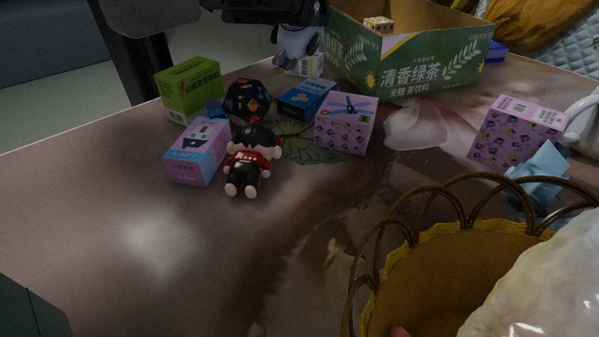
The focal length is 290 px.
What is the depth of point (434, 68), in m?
0.466
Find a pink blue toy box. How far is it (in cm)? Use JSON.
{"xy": [201, 144], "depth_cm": 32.7}
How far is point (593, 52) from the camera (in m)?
0.626
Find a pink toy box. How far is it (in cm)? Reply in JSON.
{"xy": [529, 122], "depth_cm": 30.3}
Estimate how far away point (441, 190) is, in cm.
21.5
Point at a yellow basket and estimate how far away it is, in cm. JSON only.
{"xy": [444, 286], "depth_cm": 22.2}
